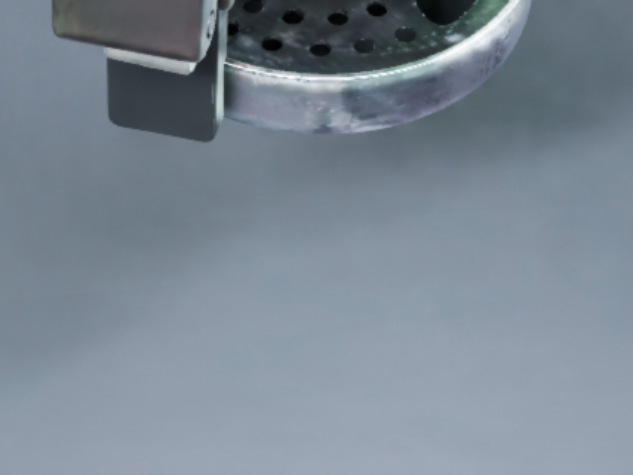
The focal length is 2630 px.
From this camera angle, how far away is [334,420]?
21.82 inches

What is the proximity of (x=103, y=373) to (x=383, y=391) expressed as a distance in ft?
0.197

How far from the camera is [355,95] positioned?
50.1 cm

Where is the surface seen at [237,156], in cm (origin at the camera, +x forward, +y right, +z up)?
(60.6, -1.8, 1.9)

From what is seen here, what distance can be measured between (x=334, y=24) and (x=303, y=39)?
23 mm

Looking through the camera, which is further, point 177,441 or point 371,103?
point 177,441

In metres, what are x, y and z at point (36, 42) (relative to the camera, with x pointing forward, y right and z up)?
(0.630, -0.067, 0.047)

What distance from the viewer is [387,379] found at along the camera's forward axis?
562 millimetres

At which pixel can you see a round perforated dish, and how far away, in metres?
(365,100), 0.503 metres

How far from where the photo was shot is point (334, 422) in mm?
554

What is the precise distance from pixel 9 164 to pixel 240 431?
3.71 inches

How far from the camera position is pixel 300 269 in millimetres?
583

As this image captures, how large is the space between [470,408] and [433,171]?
7.0 cm

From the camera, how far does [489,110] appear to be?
2.028ft

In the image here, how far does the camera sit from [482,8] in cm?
51.6

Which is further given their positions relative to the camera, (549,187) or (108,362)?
(549,187)

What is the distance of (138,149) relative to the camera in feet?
1.991

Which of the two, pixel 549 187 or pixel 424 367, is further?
pixel 549 187
